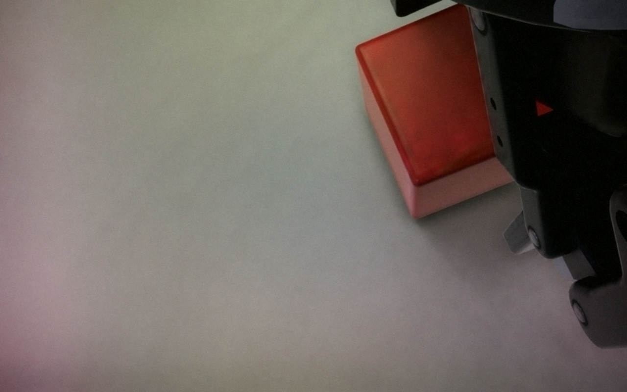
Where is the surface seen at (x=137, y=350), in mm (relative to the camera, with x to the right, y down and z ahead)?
(-66, 58, 229)

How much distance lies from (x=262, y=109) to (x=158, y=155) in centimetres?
4.6

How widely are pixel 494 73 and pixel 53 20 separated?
0.749ft

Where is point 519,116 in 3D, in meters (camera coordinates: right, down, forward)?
(0.036, -0.014, 0.107)

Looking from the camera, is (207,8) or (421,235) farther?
(207,8)

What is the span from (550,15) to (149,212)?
200mm

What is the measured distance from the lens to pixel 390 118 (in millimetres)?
182

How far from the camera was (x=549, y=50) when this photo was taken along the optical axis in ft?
0.311

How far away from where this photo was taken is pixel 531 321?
21.1 cm

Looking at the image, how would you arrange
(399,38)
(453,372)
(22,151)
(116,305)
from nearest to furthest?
(399,38), (453,372), (116,305), (22,151)

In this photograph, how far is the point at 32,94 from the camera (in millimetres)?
263

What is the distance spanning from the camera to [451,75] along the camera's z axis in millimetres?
183

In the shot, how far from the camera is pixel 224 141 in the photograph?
0.801ft

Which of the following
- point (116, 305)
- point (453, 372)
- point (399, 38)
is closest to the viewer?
point (399, 38)

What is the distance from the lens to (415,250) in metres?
0.222

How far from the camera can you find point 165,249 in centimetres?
23.7

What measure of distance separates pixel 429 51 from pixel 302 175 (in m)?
0.073

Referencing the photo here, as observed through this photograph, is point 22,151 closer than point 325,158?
No

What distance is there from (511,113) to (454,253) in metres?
0.120

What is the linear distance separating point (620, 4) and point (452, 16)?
0.433ft

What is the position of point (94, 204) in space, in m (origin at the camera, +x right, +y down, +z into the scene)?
(-0.088, 0.003, 0.246)

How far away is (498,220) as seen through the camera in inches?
8.68

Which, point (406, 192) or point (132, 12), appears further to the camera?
point (132, 12)
